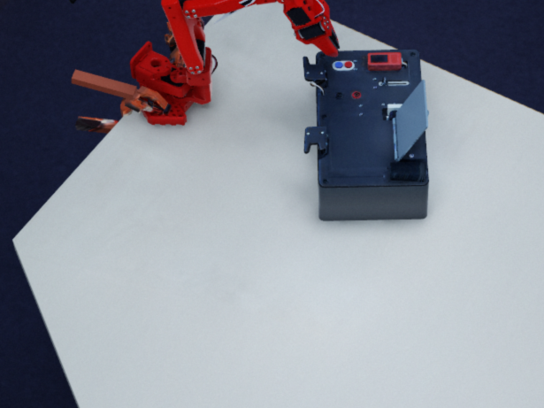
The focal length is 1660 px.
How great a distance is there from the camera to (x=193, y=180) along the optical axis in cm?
243.4

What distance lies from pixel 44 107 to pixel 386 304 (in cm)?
140.2

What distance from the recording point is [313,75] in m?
2.41

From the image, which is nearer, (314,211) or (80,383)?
(80,383)

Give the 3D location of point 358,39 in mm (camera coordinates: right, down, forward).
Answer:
(135, -257, 2592)

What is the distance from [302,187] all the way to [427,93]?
0.849 feet

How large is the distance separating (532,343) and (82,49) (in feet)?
5.35

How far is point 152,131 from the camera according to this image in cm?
249.4

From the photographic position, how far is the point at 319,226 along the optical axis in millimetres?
2377

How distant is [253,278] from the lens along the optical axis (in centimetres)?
232.6

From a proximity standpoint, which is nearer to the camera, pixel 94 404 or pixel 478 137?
pixel 94 404

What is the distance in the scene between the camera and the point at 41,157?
11.197 feet

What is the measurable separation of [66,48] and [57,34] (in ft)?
0.15

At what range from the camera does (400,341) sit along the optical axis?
7.399ft

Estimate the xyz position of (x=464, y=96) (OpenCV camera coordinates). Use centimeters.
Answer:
(29.2, -16.2, 251.3)

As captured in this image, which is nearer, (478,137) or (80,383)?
(80,383)

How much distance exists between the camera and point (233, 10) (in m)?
2.31
